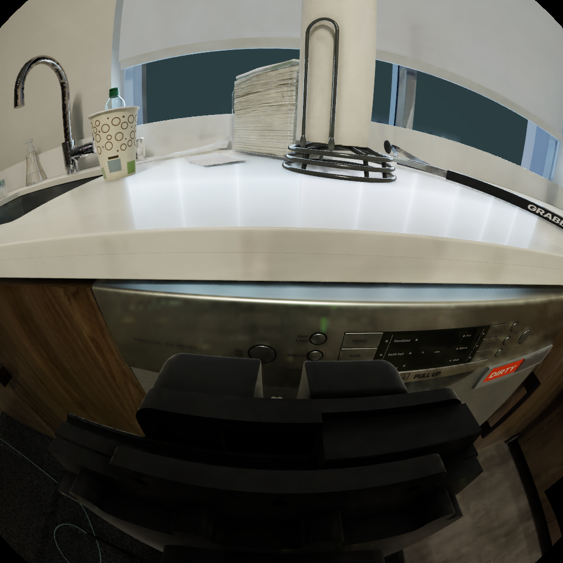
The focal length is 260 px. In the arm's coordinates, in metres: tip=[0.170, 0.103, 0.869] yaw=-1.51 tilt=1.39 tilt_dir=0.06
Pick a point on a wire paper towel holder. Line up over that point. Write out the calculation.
Wire paper towel holder: at (300, 149)
Spot straight below the gripper: (273, 515)
Error right in the image ~ 0.020 m
Error up in the image ~ 0.259 m
Image right, in the arm's axes = (cos(yaw), sin(yaw)) = (cos(-1.51), sin(-1.51)) = (0.061, -0.998)
Image up, in the arm's axes = (-sin(yaw), cos(yaw)) = (0.998, 0.061)
Move = error right * image right + error up * image up = 0.020 * (0.061, -0.998) + 0.259 * (0.998, 0.061) = (0.260, -0.004) m
New position = tip + move = (0.170, 0.103) + (0.260, -0.004) = (0.430, 0.099) m
Distance to move = sqrt(0.260**2 + (-0.004)**2) = 0.260 m
Lined up before moving (within 0.02 m)? 0.260 >= 0.02, so no
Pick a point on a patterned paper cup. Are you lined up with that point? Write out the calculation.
Patterned paper cup: at (114, 159)
Spot straight below the gripper: (273, 515)
Error right in the image ~ -0.262 m
Error up in the image ~ 0.278 m
Image right, in the arm's axes = (cos(yaw), sin(yaw)) = (cos(-1.51), sin(-1.51)) = (0.061, -0.998)
Image up, in the arm's axes = (-sin(yaw), cos(yaw)) = (0.998, 0.061)
Move = error right * image right + error up * image up = -0.262 * (0.061, -0.998) + 0.278 * (0.998, 0.061) = (0.261, 0.278) m
New position = tip + move = (0.170, 0.103) + (0.261, 0.278) = (0.431, 0.381) m
Distance to move = sqrt(0.261**2 + 0.278**2) = 0.381 m
Lined up (within 0.02 m)? 0.381 >= 0.02, so no
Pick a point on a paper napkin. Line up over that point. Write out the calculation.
Paper napkin: at (220, 158)
Spot straight below the gripper: (273, 515)
Error right in the image ~ -0.123 m
Error up in the image ~ 0.421 m
Image right, in the arm's axes = (cos(yaw), sin(yaw)) = (cos(-1.51), sin(-1.51)) = (0.061, -0.998)
Image up, in the arm's axes = (-sin(yaw), cos(yaw)) = (0.998, 0.061)
Move = error right * image right + error up * image up = -0.123 * (0.061, -0.998) + 0.421 * (0.998, 0.061) = (0.413, 0.148) m
New position = tip + move = (0.170, 0.103) + (0.413, 0.148) = (0.583, 0.251) m
Distance to move = sqrt(0.413**2 + 0.148**2) = 0.439 m
Lined up before moving (within 0.02 m)? 0.439 >= 0.02, so no
